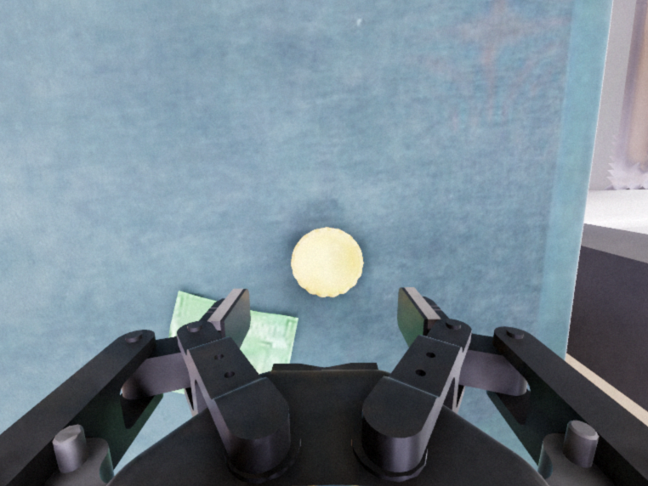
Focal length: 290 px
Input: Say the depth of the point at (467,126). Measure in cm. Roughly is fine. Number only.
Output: 19
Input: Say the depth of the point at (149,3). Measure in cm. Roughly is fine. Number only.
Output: 18
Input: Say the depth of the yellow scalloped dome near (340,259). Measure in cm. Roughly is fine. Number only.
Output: 21
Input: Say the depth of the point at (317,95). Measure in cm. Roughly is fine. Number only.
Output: 19
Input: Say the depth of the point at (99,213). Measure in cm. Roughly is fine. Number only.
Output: 21
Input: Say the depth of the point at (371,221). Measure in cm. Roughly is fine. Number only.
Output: 21
